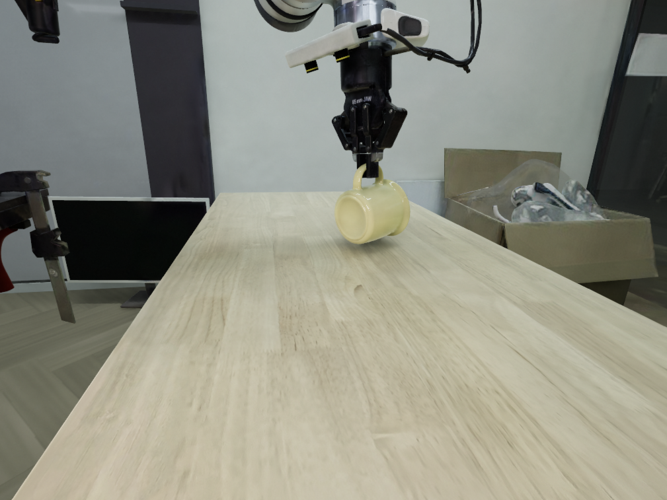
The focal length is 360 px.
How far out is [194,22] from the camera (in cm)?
170.6

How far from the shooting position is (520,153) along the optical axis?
2095 mm

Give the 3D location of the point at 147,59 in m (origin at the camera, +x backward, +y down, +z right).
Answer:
(-1.722, -0.910, -0.885)

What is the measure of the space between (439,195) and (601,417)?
2014 mm

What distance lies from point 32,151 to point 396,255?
6.713 ft

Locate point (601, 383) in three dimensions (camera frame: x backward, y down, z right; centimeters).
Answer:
(-27.3, 10.1, 20.2)

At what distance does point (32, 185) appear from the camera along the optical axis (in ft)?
1.794

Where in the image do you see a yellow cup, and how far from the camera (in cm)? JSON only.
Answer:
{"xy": [364, 216], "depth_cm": 53.6}

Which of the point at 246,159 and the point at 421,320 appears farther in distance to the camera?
the point at 246,159

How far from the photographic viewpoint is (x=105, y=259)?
173.0cm

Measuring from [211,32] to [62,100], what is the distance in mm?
780

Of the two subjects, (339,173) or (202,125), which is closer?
(202,125)

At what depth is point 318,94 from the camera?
191.0 centimetres

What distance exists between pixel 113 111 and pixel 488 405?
6.821 ft

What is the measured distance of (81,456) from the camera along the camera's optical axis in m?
0.203

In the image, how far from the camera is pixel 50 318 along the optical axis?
171.0 centimetres

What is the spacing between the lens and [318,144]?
6.533 feet
